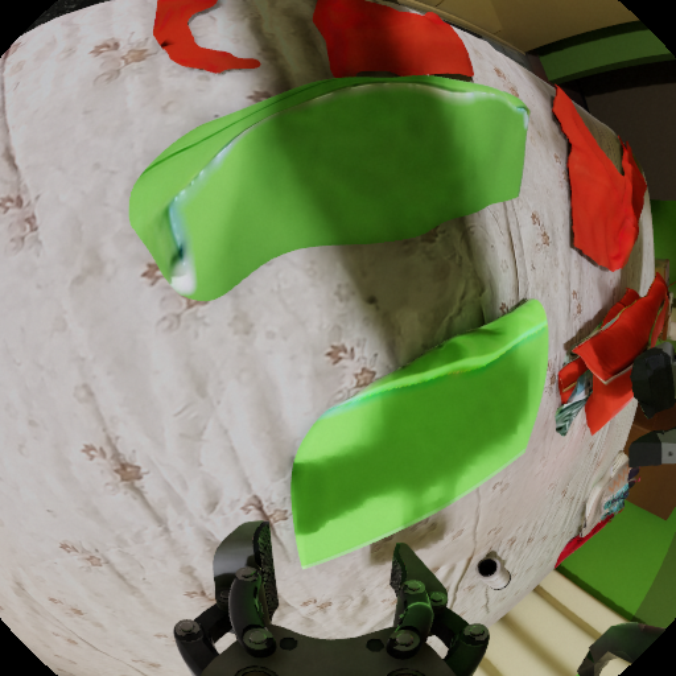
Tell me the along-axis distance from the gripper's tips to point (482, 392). roughly 5.6 centimeters
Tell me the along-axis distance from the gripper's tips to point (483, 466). roughly 9.4 centimeters
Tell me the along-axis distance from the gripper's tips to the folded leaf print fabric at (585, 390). roughly 13.5 centimeters
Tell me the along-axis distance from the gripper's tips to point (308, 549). roughly 4.7 centimeters
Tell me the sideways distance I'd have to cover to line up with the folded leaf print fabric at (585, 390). 30.1 centimeters right
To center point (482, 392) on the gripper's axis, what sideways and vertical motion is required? 10.7 centimeters right / 8.0 centimeters up
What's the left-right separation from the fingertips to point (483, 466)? 13.3 centimeters right
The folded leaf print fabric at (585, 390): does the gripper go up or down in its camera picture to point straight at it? up
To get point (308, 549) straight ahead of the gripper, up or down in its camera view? down
